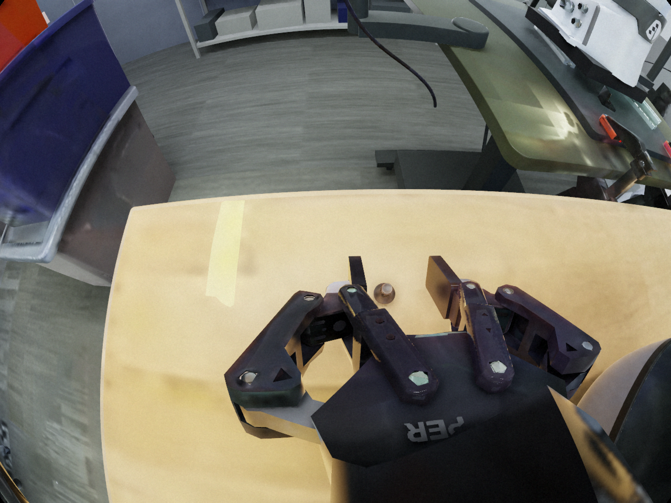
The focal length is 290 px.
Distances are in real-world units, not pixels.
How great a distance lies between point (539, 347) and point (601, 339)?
15.9cm

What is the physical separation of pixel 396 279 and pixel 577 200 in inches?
8.85

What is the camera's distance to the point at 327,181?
113.4cm

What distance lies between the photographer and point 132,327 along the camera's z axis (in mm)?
187

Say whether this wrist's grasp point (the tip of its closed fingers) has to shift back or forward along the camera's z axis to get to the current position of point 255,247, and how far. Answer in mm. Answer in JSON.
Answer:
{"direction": "forward", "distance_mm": 40}

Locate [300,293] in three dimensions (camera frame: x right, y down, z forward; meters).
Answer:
(-0.015, 0.018, 0.120)

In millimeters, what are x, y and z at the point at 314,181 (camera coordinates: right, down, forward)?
(-84, -286, 1136)

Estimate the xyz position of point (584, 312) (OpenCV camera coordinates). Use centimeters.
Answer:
(21.6, 5.2, 17.9)

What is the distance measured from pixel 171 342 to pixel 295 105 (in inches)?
55.88

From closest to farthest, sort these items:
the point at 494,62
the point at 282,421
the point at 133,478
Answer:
the point at 282,421
the point at 133,478
the point at 494,62

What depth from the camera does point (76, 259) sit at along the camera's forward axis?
606mm

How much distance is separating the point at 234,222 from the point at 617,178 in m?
0.44

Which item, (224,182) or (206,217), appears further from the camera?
(224,182)

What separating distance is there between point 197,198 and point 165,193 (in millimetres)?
165

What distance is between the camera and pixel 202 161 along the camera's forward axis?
47.73 inches

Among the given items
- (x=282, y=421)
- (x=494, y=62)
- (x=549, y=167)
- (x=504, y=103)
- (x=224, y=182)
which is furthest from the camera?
(x=224, y=182)

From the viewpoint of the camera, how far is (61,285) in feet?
3.22

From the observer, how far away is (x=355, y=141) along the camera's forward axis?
1.22 m

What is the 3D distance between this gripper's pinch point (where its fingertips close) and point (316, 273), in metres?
0.06

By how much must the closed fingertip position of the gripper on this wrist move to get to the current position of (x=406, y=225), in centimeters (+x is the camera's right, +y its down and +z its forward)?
(1.9, -3.1, 4.4)

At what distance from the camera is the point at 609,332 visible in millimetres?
168

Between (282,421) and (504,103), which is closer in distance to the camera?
(282,421)

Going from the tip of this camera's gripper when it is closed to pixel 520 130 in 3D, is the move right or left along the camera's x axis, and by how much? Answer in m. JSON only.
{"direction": "right", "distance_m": 0.153}

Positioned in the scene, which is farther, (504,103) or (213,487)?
(504,103)

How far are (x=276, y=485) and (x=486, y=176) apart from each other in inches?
32.21

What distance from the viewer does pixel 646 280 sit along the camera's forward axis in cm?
18.3

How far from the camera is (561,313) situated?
18.0 centimetres
